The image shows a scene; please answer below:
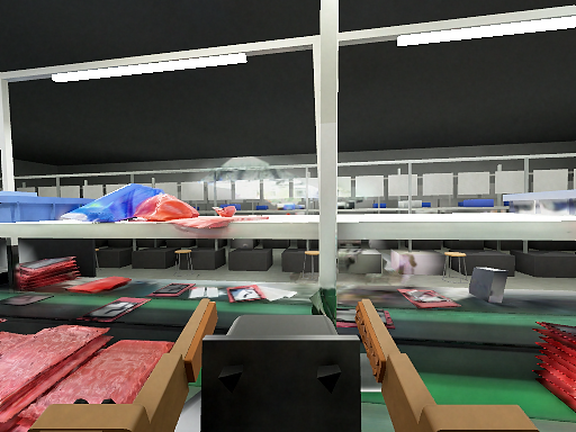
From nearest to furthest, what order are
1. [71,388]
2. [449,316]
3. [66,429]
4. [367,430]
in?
[66,429] < [367,430] < [71,388] < [449,316]

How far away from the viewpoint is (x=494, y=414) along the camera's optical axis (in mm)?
67

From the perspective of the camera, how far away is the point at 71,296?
150.1 centimetres

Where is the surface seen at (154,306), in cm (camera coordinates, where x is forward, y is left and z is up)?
(132.2, 70.5, -47.9)

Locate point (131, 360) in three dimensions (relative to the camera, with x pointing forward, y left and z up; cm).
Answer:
(70.6, 44.3, -40.8)

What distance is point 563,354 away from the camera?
0.677 metres

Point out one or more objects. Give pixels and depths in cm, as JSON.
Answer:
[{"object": "red plastic packaging", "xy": [180, 216], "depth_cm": 77.5}, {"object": "flat red-pink packet", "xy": [140, 302], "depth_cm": 137.7}, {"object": "pinkish-red padded pouch", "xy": [54, 350], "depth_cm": 68.1}]

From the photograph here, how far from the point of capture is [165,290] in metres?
1.545

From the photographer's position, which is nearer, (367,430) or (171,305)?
(367,430)

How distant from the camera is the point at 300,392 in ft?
0.139

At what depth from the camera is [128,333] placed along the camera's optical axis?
1.019 m

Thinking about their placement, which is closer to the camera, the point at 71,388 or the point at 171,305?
the point at 71,388

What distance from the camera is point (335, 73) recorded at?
58.9cm

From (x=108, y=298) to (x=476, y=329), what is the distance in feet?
6.117

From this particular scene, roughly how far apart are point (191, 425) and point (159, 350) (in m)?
0.264

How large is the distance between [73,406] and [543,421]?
0.923 meters

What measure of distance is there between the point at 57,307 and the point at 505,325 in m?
2.154

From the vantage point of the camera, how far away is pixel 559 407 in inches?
24.13
